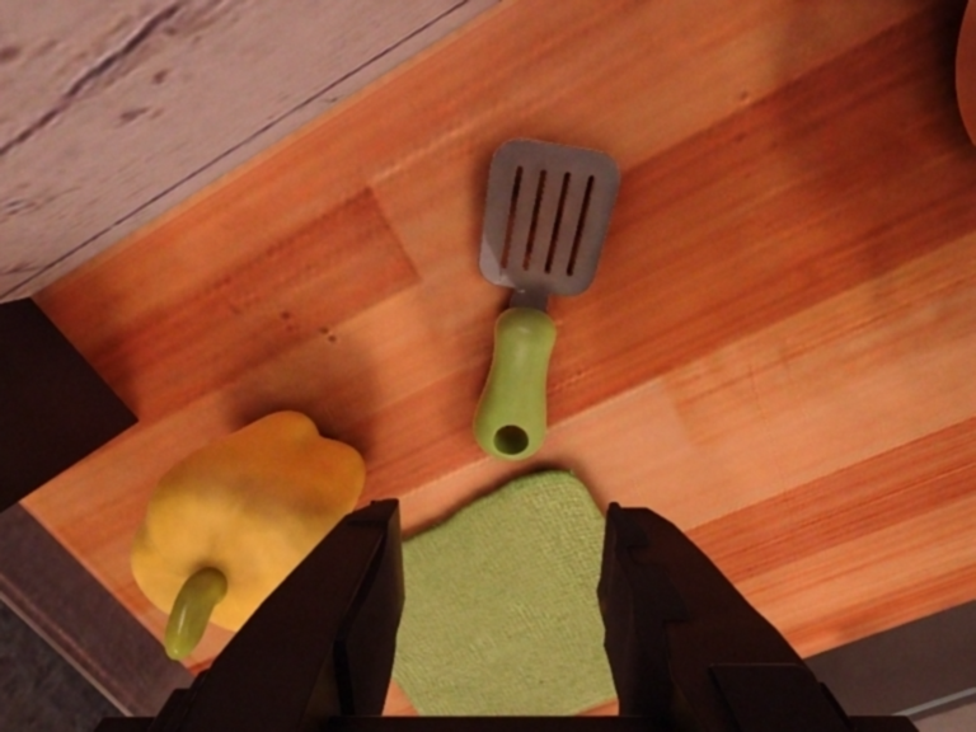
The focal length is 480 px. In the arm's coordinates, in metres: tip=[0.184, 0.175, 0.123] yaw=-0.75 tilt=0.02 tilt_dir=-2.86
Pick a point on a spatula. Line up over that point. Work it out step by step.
Spatula: pixel (528, 369)
Spot straight below the gripper: (498, 413)
Offset right in the picture: about 0.007 m
Offset up in the picture: about 0.022 m
Picture right, in the arm's axes = (cos(yaw), sin(yaw)) = (cos(-0.75), sin(-0.75)) = (0.732, -0.682)
Picture up, in the arm's axes = (-sin(yaw), cos(yaw)) = (0.682, 0.732)
Move = offset right * picture right + offset up * picture up = 0.007 * (0.732, -0.682) + 0.022 * (0.682, 0.732) = (0.020, 0.011) m
New position = tip + move = (0.184, 0.175) + (0.020, 0.011) = (0.204, 0.186) m
Distance to move = sqrt(0.020^2 + 0.011^2) = 0.023 m
Lined up before moving (within 0.02 m)? 0.023 >= 0.02, so no
